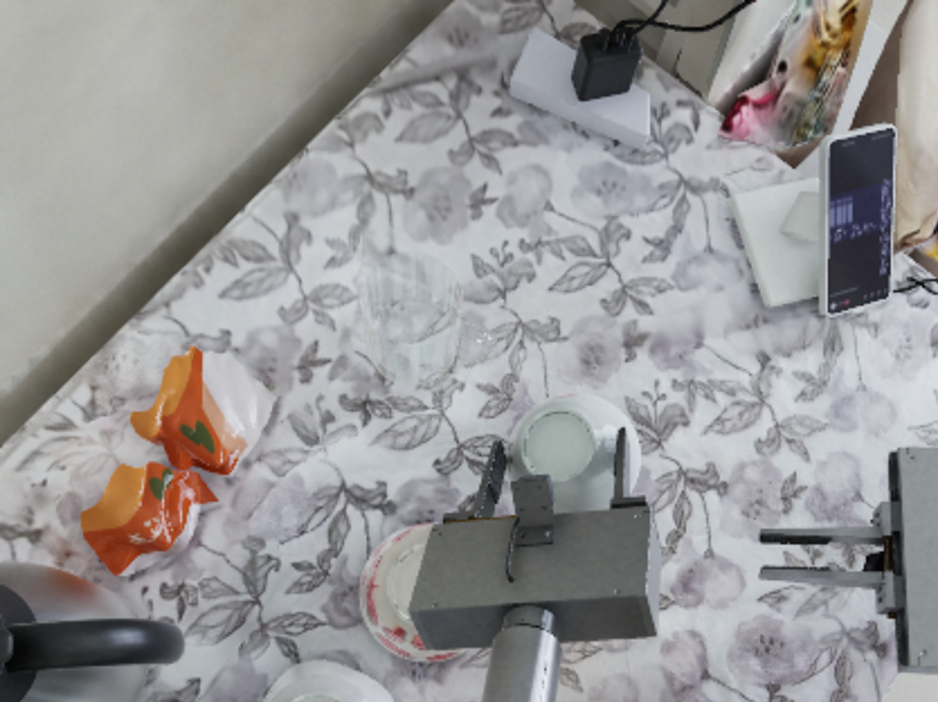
<question>width of the orange snack packet located at (x=120, y=527)?
1: 9.5 cm
2: 4.8 cm</question>
<answer>1: 9.5 cm</answer>
<question>hey which is further back, the steel thermos jug located at (x=86, y=633) or the white power strip located at (x=585, y=88)
1: the steel thermos jug
2: the white power strip</question>
<answer>2: the white power strip</answer>
<question>What depth does the camera see the orange snack packet located at (x=120, y=527) at?
1: 84.1 cm
2: 42.4 cm</question>
<answer>1: 84.1 cm</answer>
<question>Sanity check: how long is the phone located at (x=851, y=183) really?
1: 23.8 cm
2: 7.7 cm
3: 11.2 cm
4: 16.4 cm</question>
<answer>4: 16.4 cm</answer>
